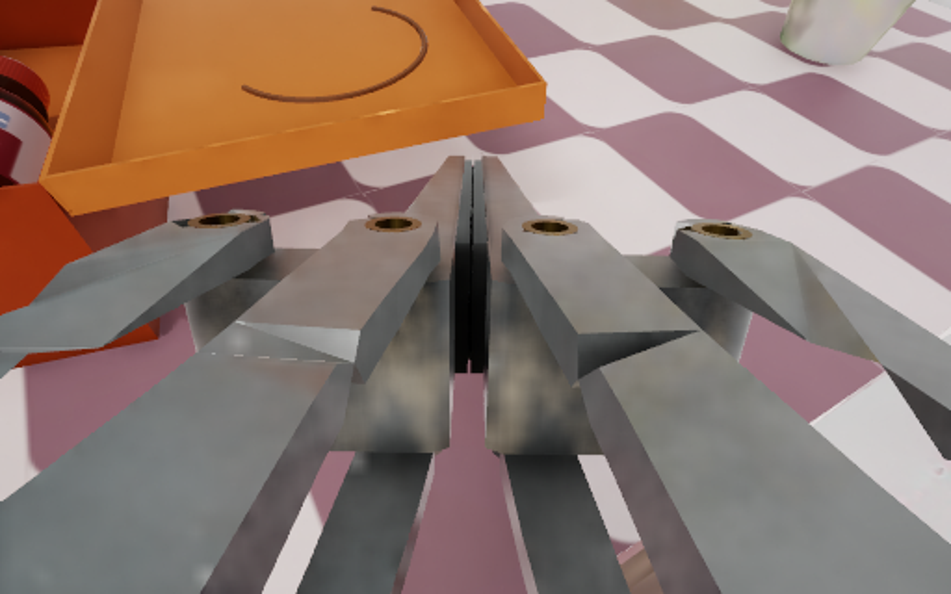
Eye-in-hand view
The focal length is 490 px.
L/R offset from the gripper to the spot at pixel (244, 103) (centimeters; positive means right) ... -7
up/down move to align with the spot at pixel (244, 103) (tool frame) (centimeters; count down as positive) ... -2
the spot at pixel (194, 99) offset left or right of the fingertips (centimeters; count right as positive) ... -9
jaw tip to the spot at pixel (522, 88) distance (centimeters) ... 4
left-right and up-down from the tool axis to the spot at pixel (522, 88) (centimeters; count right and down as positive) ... 1, -3
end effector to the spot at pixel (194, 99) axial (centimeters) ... 4
